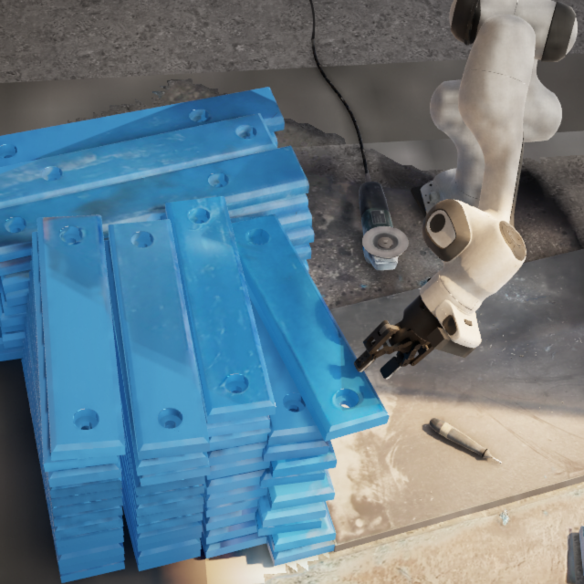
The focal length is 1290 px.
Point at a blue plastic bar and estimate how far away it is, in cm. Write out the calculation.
Pixel: (324, 370)
Edges: (273, 342), (330, 312)
Span in the image = √((330 − 273)² + (342 − 312)²) = 64 px
True span ≈ 11.6 cm
Distance from the camera = focal length × true span ÷ span in the image = 1290 × 11.6 ÷ 64 = 233.8 cm
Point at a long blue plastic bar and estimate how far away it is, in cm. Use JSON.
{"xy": [229, 144], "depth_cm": 251.5}
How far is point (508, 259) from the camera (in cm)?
203.1
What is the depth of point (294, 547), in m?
2.260
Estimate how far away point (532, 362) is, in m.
2.559
